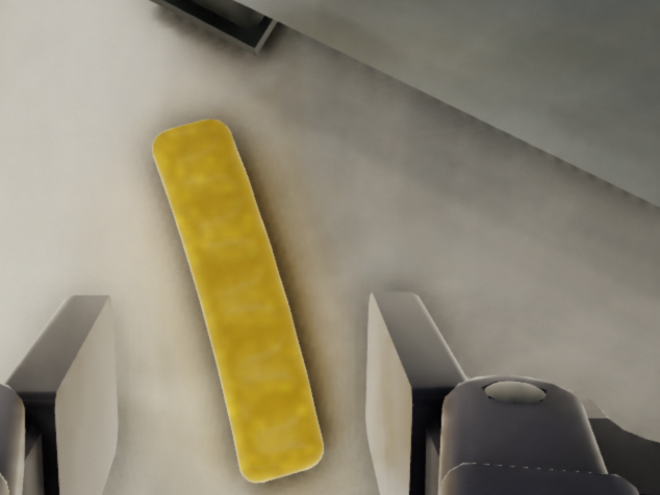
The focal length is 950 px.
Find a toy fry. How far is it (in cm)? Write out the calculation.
Position in the image: (280, 437)
Endpoints: (191, 122), (288, 475)
Span in pixels = √((288 - 191)² + (475 - 122)²) = 366 px
Real span ≈ 5.2 cm
Distance = focal length · real span / span in pixels = 950 · 5.2 / 366 = 13.5 cm
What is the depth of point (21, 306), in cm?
14.4
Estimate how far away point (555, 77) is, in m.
0.097
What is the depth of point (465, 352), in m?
0.142
